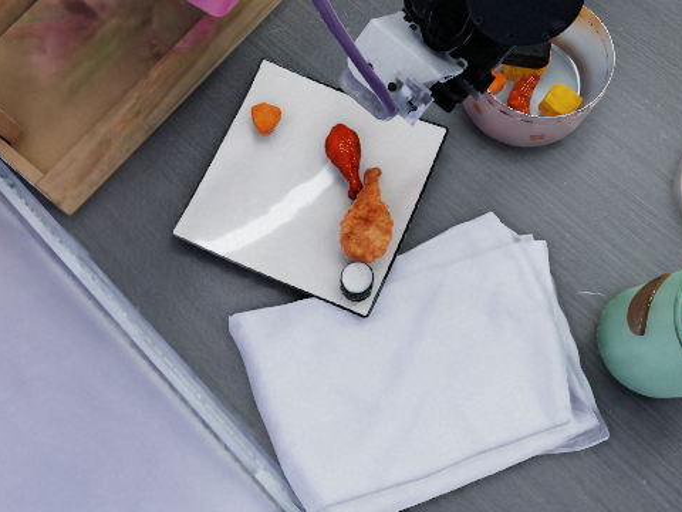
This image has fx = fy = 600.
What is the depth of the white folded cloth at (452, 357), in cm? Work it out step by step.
Physical size ≈ 30.8 cm
Edges: (262, 422), (566, 320)
Apparent size = √((566 − 262)² + (422 − 320)²) = 321 px
Depth = focal length × physical size / apparent size = 600 × 30.8 / 321 = 57.6 cm
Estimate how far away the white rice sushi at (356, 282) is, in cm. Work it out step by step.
Physical size ≈ 3.9 cm
Edges: (356, 261), (356, 302)
Apparent size = 302 − 261 = 41 px
Depth = focal length × physical size / apparent size = 600 × 3.9 / 41 = 57.1 cm
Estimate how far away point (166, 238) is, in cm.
63.4
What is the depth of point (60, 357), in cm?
43.5
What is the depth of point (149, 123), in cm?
65.6
